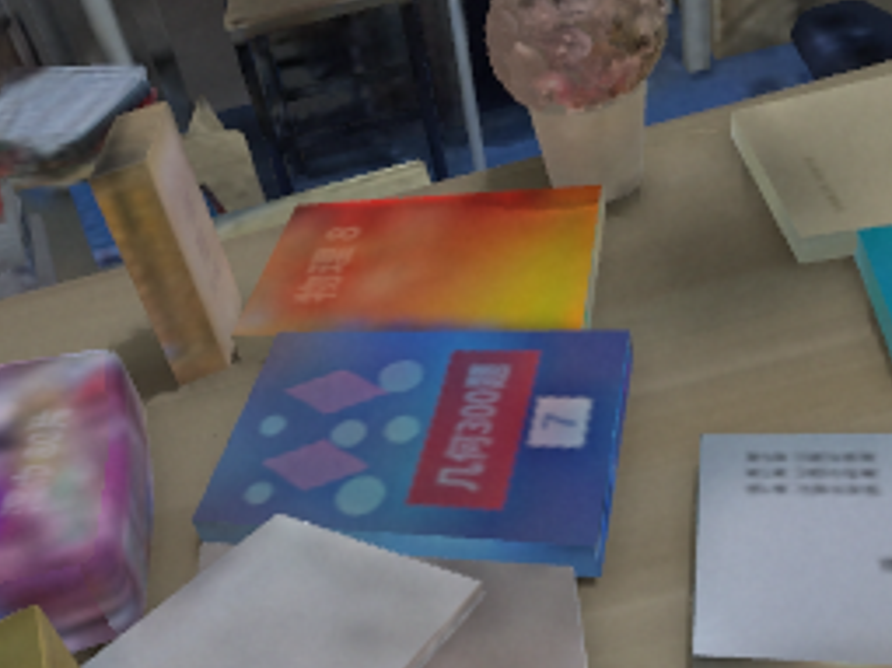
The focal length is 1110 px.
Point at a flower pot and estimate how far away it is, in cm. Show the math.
Pixel: (568, 12)
Endpoints: (490, 48), (647, 75)
Size in pixels = sqrt((647 - 490)**2 + (75 - 48)**2) = 159 px
True size ~ 10.3 cm
Depth = focal length * true size / size in pixels = 1110 * 10.3 / 159 = 71.9 cm
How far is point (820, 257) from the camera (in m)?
0.679
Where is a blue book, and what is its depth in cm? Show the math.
Pixel: (522, 403)
Endpoints: (237, 419), (618, 454)
Size in pixels = sqrt((618 - 237)**2 + (454 - 419)**2) = 383 px
True size ~ 22.6 cm
Depth = focal length * true size / size in pixels = 1110 * 22.6 / 383 = 65.5 cm
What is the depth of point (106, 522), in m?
0.582
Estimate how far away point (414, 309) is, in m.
0.711
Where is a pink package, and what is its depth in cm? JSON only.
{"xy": [36, 543], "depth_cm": 57.7}
